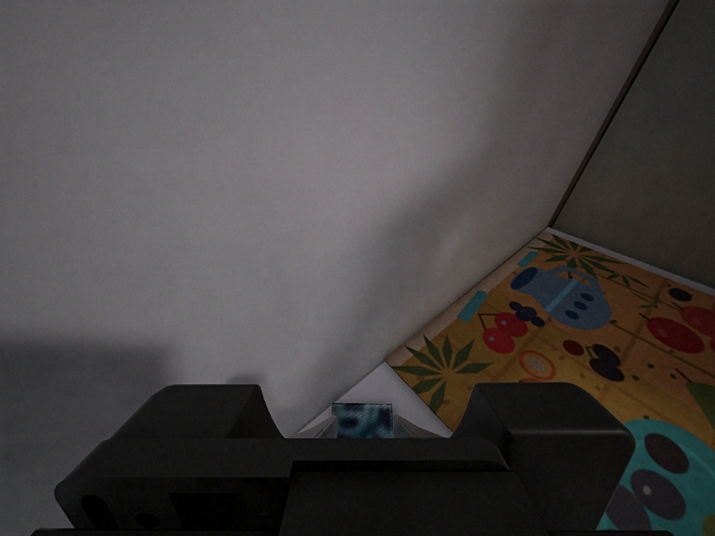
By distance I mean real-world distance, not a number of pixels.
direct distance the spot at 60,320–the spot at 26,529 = 0.09 meters
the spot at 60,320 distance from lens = 0.06 meters
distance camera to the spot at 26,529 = 0.09 meters
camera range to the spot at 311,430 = 0.10 meters
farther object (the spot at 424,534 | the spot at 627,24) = the spot at 627,24
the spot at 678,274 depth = 0.29 meters
